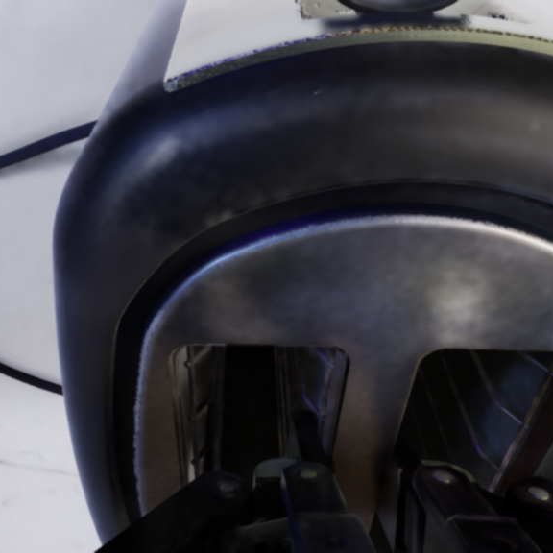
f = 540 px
Input: Lateral offset direction of the toaster power cord at x=83, y=134 relative to the TCP: left or right?
Output: Left
Input: How far from the camera would you say the toaster power cord at x=83, y=134 is?
Output: 28.6 cm
Input: vertical gripper-frame offset to the toaster power cord at x=83, y=134?
Output: 10.7 cm up
